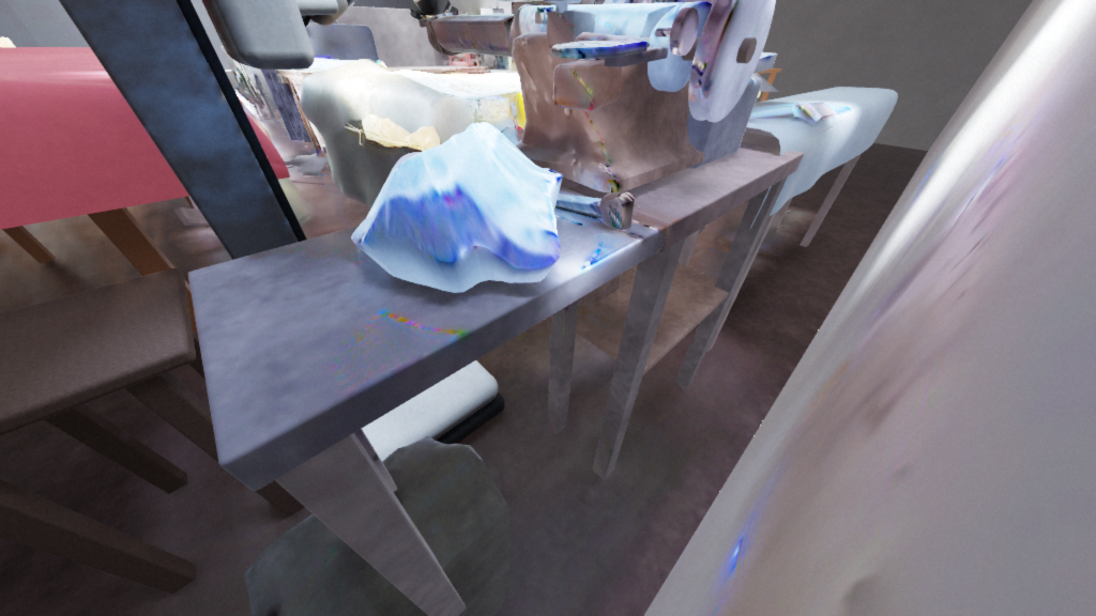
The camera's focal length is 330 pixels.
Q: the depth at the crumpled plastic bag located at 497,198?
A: 28.7 centimetres.
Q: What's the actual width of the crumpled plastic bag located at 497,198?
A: 15.8 centimetres.
